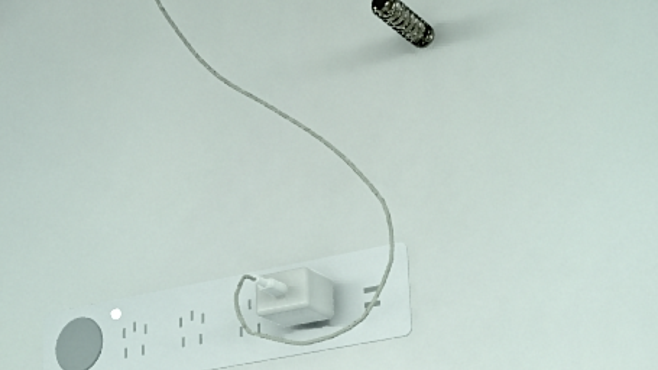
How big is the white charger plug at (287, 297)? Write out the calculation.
True span ≈ 4.6 cm
Edges: (256, 303), (332, 290)
Apparent span = √((332 - 256)² + (303 - 290)²) = 77 px
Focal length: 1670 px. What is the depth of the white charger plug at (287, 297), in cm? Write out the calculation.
Depth = focal length × true span / apparent span = 1670 × 4.6 / 77 = 99.8 cm
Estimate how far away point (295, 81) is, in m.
1.059
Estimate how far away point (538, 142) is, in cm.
96.4
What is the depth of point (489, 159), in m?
0.975
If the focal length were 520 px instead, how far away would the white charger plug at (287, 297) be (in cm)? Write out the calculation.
Depth = focal length × true span / apparent span = 520 × 4.6 / 77 = 31.1 cm
